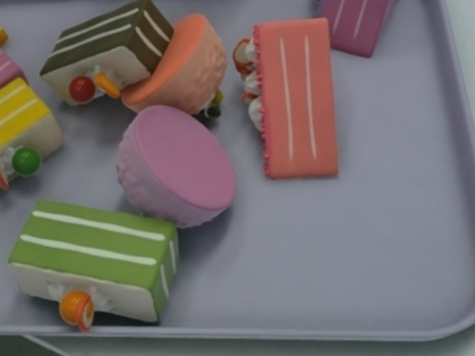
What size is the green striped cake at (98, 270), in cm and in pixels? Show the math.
True size ≈ 6.9 cm
Edges: (9, 255), (171, 284)
Size in pixels = sqrt((171 - 9)^2 + (284 - 255)^2) = 165 px
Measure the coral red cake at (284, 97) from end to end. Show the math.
True size ≈ 7.3 cm
Edges: (278, 21), (291, 177)
Size in pixels = sqrt((291 - 278)^2 + (177 - 21)^2) = 157 px
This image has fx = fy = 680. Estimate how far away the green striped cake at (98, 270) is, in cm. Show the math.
Distance = focal length * true size / size in pixels = 680 * 6.9 / 165 = 28.4 cm
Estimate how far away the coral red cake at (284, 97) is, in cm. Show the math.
Distance = focal length * true size / size in pixels = 680 * 7.3 / 157 = 31.6 cm
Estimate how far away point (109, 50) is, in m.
0.32
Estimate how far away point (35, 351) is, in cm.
110.3
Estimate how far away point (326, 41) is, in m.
0.31
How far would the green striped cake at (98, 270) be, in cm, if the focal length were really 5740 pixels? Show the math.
Distance = focal length * true size / size in pixels = 5740 * 6.9 / 165 = 240.0 cm
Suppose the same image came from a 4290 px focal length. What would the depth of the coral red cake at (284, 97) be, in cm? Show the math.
Distance = focal length * true size / size in pixels = 4290 * 7.3 / 157 = 199.5 cm
